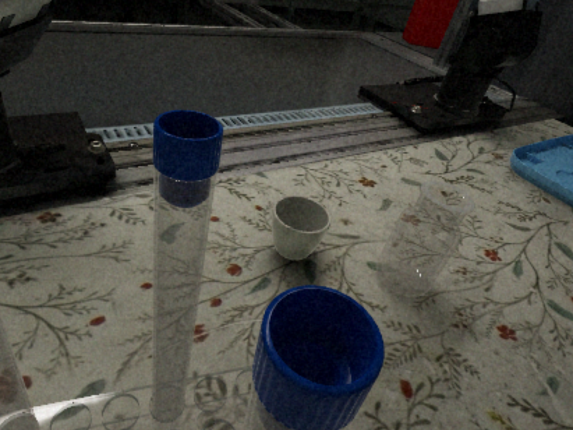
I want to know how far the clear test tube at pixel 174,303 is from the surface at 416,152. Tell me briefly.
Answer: 0.444 m or so.
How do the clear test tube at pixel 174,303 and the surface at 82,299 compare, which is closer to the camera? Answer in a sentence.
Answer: The clear test tube at pixel 174,303 is in front.
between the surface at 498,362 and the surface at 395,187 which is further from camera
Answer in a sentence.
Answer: It's the surface at 395,187.
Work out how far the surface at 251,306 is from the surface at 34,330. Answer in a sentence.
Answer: My estimate is 0.129 m.
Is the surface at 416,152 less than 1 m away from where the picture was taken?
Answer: yep
